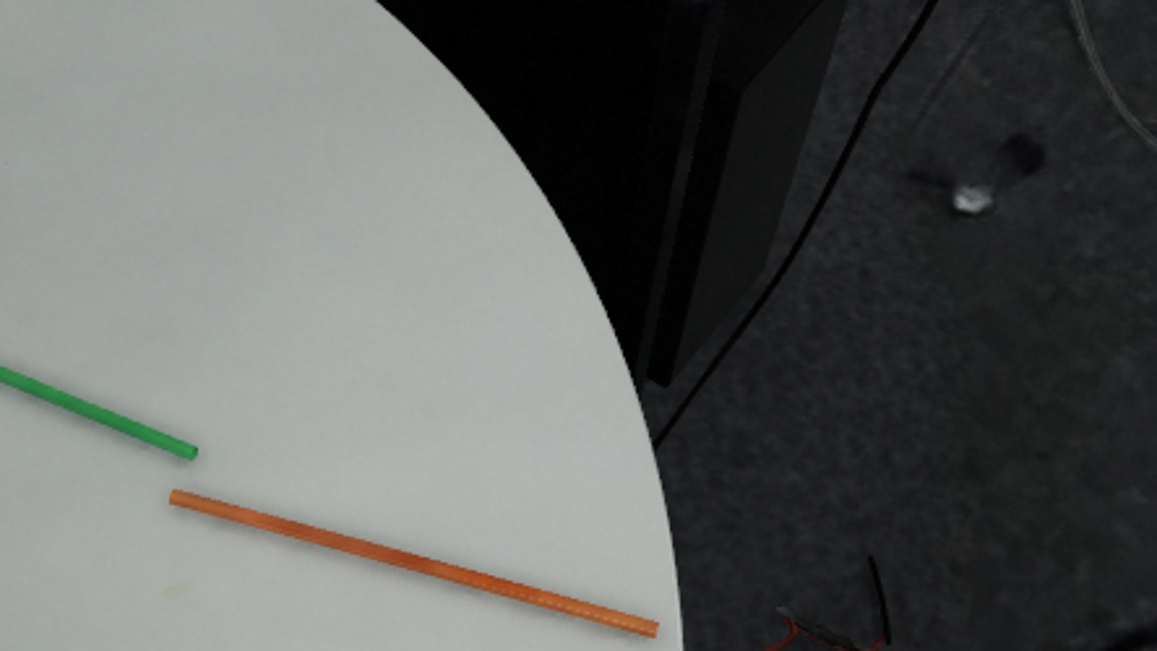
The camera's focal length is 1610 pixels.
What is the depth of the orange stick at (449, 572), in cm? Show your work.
Actual span ≈ 24.6 cm
Endpoints: (169, 494), (656, 630)
Span in the image = √((656 - 169)² + (630 - 494)²) = 506 px
Distance = focal length · actual span / span in the image = 1610 · 24.6 / 506 = 78.3 cm
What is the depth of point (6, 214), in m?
0.896
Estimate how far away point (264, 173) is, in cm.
89.9
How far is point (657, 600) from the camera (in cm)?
77.2
